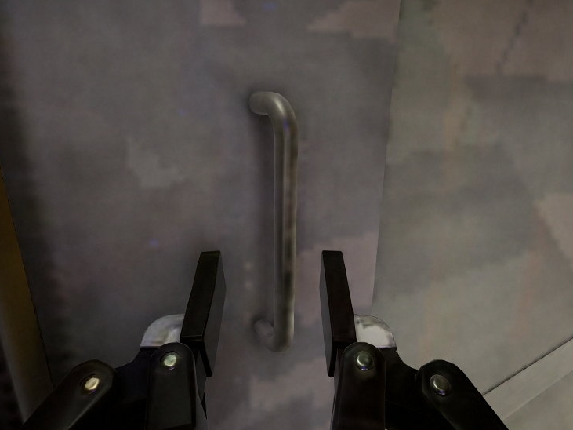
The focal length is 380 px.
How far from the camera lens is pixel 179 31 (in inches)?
5.09

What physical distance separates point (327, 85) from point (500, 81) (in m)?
0.133

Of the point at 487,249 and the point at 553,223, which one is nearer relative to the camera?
the point at 487,249

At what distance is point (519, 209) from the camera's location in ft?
0.944

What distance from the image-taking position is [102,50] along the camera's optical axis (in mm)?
119

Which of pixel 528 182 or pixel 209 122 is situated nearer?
pixel 209 122

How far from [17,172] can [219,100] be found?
71mm

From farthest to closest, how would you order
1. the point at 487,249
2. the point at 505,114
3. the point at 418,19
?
the point at 487,249
the point at 505,114
the point at 418,19

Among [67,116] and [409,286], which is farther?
[409,286]

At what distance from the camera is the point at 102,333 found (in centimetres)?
14.6

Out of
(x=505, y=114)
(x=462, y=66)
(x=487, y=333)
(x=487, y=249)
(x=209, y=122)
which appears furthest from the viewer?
(x=487, y=333)

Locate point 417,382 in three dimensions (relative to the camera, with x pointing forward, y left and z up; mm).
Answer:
(95, -33, -42)

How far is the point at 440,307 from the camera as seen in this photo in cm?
27.1

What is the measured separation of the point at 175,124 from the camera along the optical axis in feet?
0.450

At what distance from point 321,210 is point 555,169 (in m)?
0.229

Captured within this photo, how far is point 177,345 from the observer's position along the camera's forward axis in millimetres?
102

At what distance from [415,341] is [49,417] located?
23.5 centimetres

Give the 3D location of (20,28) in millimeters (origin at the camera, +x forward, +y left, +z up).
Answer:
(108, 77, 54)

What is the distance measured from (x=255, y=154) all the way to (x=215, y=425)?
13.7 centimetres

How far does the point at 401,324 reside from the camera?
0.252 m

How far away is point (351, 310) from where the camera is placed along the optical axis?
11.4 centimetres

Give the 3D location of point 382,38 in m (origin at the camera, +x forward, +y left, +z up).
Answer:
(0.174, -0.045, 0.082)

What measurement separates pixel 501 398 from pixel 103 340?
392 mm
